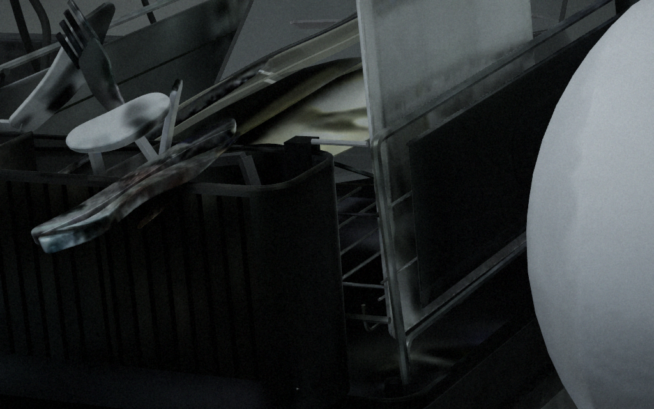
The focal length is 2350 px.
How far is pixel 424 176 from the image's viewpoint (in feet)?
3.56

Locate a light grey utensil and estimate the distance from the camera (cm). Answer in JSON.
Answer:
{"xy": [130, 130], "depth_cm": 100.5}

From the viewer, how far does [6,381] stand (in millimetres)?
1102

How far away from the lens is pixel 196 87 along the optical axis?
143.1 cm

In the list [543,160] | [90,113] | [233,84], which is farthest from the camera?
[90,113]

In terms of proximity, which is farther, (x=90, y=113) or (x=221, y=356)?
(x=90, y=113)

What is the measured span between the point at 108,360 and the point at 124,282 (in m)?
0.04

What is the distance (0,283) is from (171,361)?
93mm

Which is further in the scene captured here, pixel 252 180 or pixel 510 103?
pixel 510 103

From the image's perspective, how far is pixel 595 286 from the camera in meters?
0.43

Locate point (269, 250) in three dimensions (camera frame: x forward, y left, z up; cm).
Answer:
(101.4, 2.5, -2.0)

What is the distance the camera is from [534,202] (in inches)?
17.68

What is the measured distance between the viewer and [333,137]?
1.12 metres

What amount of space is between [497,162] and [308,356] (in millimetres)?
177

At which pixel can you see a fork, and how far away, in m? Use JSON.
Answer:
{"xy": [98, 66], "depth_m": 1.084}

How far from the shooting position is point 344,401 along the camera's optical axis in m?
1.06

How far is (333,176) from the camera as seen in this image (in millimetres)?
1044

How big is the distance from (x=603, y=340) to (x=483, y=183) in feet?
2.35

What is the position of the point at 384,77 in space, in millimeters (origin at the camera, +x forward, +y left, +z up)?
(1087, -26, 59)
